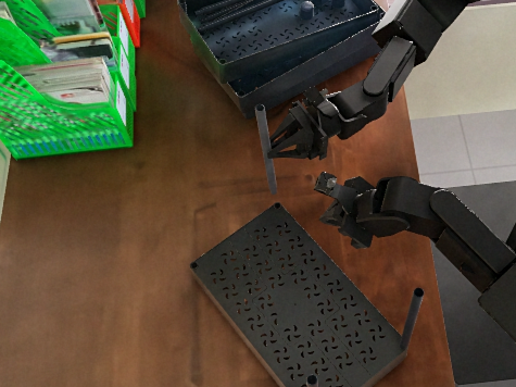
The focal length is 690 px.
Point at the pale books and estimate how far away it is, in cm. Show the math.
Location: (70, 92)
Opposite edges: (46, 100), (106, 94)
Apparent size = √((106 − 46)² + (100 − 94)²) = 60 px
True size ≈ 11.9 cm
Depth = focal length × true size / apparent size = 690 × 11.9 / 60 = 136.8 cm
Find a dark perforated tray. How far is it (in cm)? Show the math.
Location: (291, 304)
Opposite edges: (250, 350), (345, 275)
Apparent size = √((345 − 250)² + (350 − 275)²) = 121 px
True size ≈ 22.7 cm
Depth = focal length × true size / apparent size = 690 × 22.7 / 121 = 129.4 cm
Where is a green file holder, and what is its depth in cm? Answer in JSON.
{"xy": [125, 120], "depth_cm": 149.8}
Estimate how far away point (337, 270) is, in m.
1.329
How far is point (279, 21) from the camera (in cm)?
158.8
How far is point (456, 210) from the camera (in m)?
1.013
